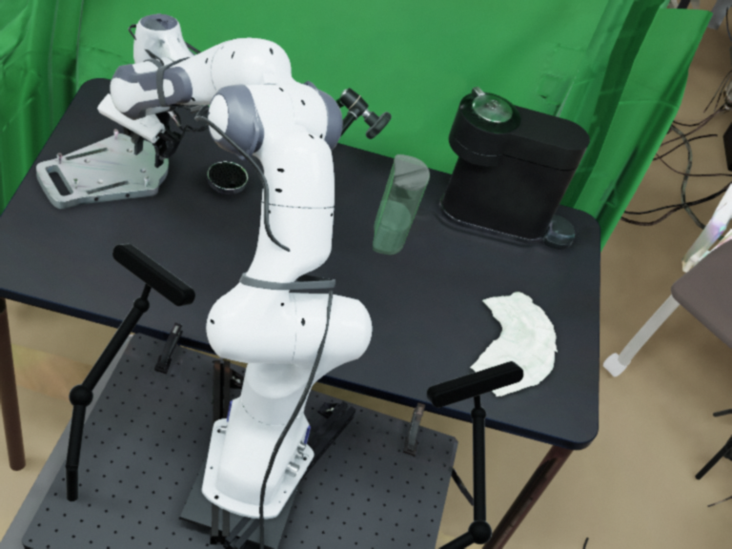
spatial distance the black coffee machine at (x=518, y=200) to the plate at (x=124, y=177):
0.88 metres
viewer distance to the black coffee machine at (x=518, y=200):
2.26 metres
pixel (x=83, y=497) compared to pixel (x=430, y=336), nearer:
pixel (x=83, y=497)
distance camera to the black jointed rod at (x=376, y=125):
2.20 metres
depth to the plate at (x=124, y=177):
2.19 metres
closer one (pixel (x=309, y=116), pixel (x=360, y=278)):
pixel (x=309, y=116)
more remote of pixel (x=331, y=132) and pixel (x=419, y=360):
pixel (x=419, y=360)
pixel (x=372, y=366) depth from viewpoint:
2.02 metres
